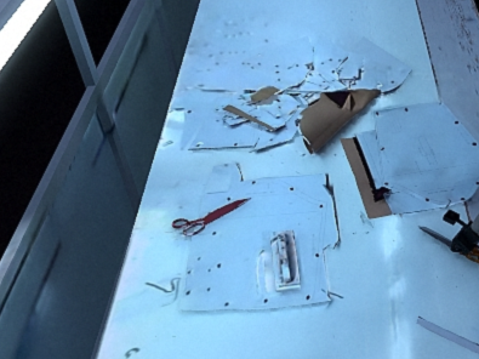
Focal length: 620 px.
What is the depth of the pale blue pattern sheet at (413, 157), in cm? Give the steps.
True size ~ 53.7 cm
Edges: (352, 174), (476, 140)
Apparent size = sqrt((476 - 352)**2 + (174 - 140)**2) = 129 px
Distance from the camera = focal length * true size / apparent size = 620 * 53.7 / 129 = 258.1 cm
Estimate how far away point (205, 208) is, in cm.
239.5
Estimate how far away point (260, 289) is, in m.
2.073
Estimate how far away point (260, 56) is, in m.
3.122
